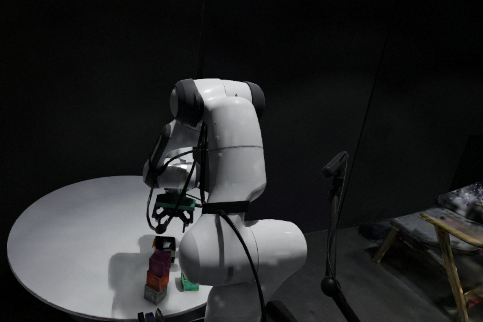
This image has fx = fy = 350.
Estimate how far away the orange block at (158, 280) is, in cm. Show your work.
Real size ≈ 7.3 cm
Edges: (146, 280), (168, 280)
Size in the image = 168 - 146 = 22 px
Distance = focal length × real size / size in the image = 350 × 7.3 / 22 = 116.1 cm
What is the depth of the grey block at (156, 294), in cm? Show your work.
Real size ≈ 7.4 cm
Edges: (144, 294), (166, 294)
Size in the image = 166 - 144 = 22 px
Distance = focal length × real size / size in the image = 350 × 7.4 / 22 = 117.7 cm
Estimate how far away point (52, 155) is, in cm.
190.3
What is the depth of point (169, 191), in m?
1.21
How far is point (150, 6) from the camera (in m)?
1.83
